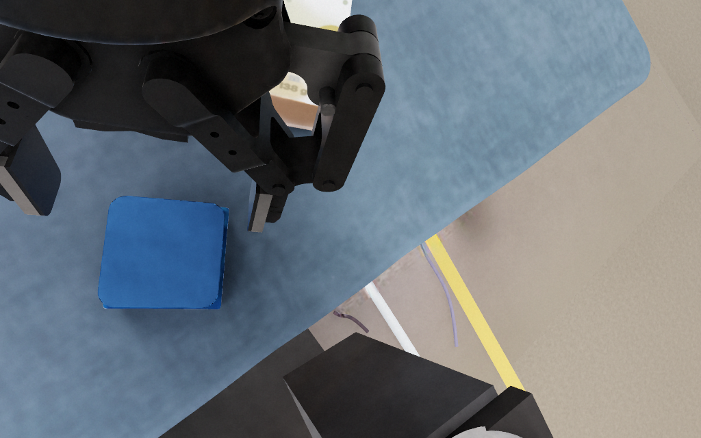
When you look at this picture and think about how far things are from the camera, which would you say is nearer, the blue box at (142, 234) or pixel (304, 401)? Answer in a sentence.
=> Out of the blue box at (142, 234) and pixel (304, 401), closest to the camera is the blue box at (142, 234).
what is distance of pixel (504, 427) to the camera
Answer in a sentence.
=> Pixel (504, 427) appears at a camera distance of 305 mm.
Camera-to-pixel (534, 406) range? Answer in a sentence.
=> Measured from the camera, pixel (534, 406) is 317 mm away.
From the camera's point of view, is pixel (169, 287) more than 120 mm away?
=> Yep.
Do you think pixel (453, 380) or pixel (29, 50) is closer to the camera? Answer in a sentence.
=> Between pixel (453, 380) and pixel (29, 50), the one more in the foreground is pixel (29, 50).
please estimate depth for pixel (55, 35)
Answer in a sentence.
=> Along the camera's viewing axis, pixel (55, 35) is 62 mm out.
